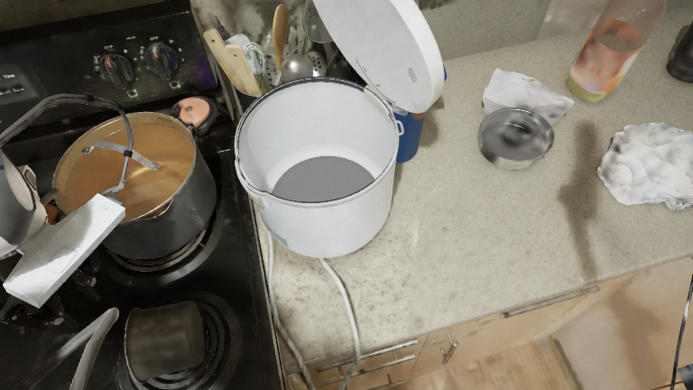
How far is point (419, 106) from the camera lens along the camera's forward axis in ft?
2.02

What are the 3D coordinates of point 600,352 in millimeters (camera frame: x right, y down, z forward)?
(713, 442, 1197)

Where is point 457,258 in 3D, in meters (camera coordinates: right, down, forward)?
(0.203, 0.117, 0.783)

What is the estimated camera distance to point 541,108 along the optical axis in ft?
2.95

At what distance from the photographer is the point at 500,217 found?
82.5 cm

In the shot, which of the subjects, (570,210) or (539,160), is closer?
(570,210)

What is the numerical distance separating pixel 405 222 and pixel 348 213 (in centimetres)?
21.0

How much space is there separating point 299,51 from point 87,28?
1.325 ft

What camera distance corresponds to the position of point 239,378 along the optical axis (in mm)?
648

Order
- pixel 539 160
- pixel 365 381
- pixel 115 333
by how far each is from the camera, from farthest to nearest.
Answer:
pixel 365 381 > pixel 539 160 > pixel 115 333

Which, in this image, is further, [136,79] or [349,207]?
[136,79]

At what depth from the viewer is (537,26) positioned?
1056 millimetres

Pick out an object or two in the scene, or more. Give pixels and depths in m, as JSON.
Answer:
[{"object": "white cloth", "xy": [638, 168], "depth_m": 0.838}, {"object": "steel dish", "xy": [512, 126], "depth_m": 0.942}, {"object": "grey pot", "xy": [182, 210], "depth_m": 0.689}, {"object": "plastic bottle", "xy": [623, 24], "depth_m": 0.815}, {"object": "white rice cooker", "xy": [318, 151], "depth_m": 0.914}, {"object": "white crumpled packet", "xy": [502, 82], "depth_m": 0.912}]

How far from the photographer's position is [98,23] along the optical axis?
0.67 metres

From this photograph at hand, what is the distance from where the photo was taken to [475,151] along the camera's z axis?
0.91 metres

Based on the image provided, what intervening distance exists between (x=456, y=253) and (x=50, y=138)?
0.80 metres

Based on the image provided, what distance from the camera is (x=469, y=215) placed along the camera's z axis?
0.83 m

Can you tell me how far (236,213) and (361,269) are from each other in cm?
25.6
